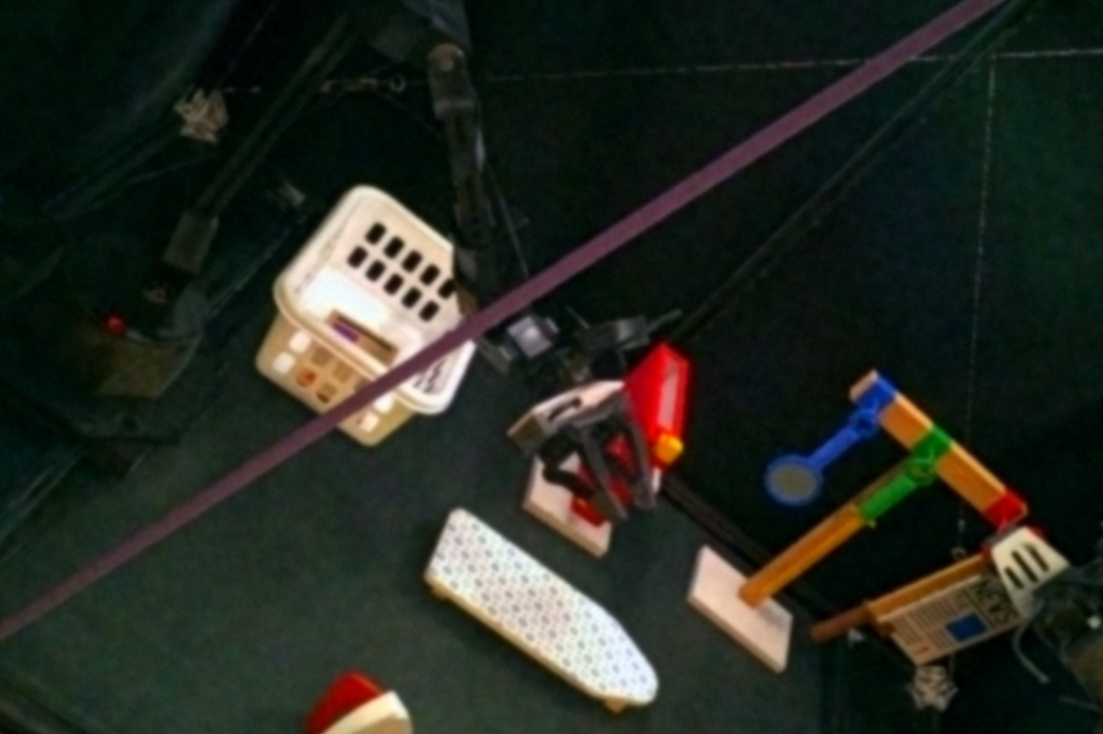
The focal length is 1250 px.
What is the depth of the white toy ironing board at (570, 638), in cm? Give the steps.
Actual span ≈ 27.9 cm
Opposite edges: (435, 542), (653, 697)
Span in pixels = √((653 − 435)² + (697 − 542)²) = 267 px
Distance = focal length × actual span ÷ span in pixels = 1250 × 27.9 ÷ 267 = 130.6 cm
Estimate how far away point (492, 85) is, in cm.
135.8
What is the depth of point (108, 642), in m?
0.967
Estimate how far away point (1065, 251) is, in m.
1.343
